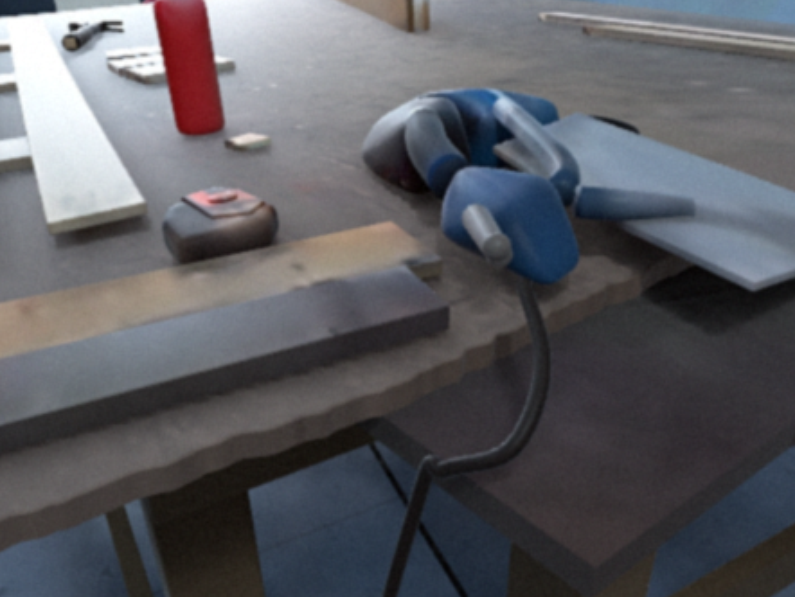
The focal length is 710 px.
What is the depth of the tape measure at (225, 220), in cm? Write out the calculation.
Actual size ~ 8.5 cm
Endpoints: (162, 233), (274, 210)
Size in pixels = sqrt((274 - 162)**2 + (233 - 210)**2) = 114 px
Distance from the camera = focal length * actual size / size in pixels = 710 * 8.5 / 114 = 52.9 cm
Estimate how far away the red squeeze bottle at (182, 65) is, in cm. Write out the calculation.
Actual size ~ 5.6 cm
Endpoints: (165, 69), (215, 59)
Size in pixels = sqrt((215 - 165)**2 + (69 - 59)**2) = 51 px
Distance from the camera = focal length * actual size / size in pixels = 710 * 5.6 / 51 = 78.0 cm
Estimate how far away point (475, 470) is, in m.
0.329
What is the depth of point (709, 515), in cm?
140.1
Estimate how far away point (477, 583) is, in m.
1.286
